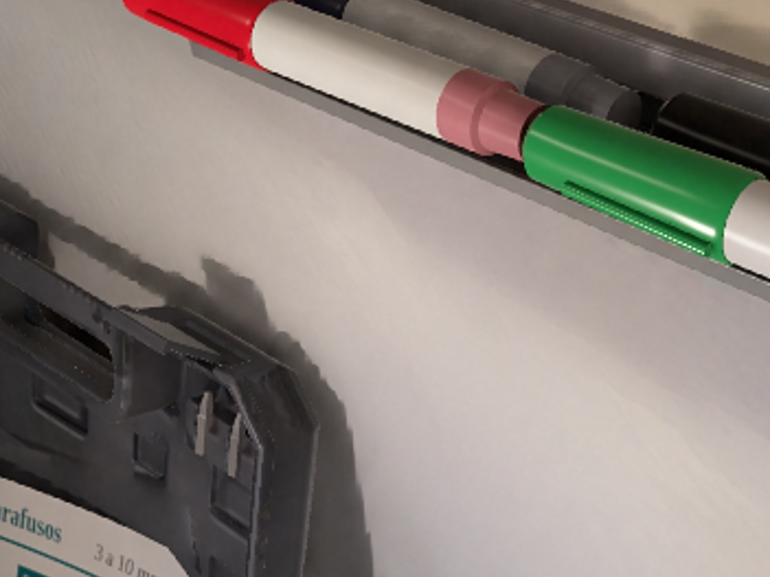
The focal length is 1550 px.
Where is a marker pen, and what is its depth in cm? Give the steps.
Position in the image: (240, 18)
Edge pixels: (317, 89), (343, 22)
Apparent span = sqrt((343 - 317)^2 + (89 - 22)^2) = 72 px
Actual span: about 1.6 cm
Distance = focal length * actual span / apparent span = 1550 * 1.6 / 72 = 34.4 cm
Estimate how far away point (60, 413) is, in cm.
63.9
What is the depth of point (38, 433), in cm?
64.9
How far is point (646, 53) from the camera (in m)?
0.33
